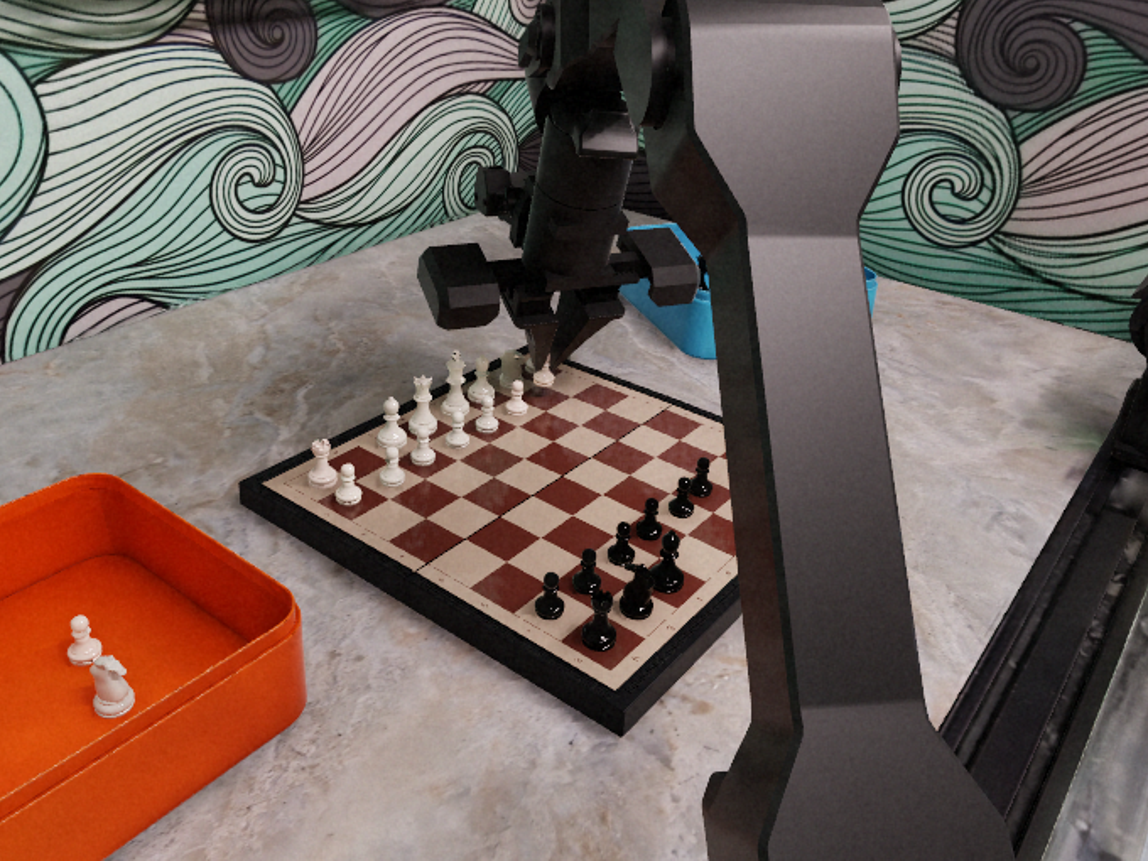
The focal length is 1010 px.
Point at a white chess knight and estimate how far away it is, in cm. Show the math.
Position in the image: (112, 698)
Edge pixels: (109, 656), (115, 717)
Apparent size = sqrt((115 - 109)**2 + (717 - 656)**2) = 61 px
Actual size ~ 2.9 cm
Distance = focal length * actual size / apparent size = 1010 * 2.9 / 61 = 48.0 cm
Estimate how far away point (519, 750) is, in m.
0.47
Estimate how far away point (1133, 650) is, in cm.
54.7
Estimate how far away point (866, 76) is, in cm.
31.2
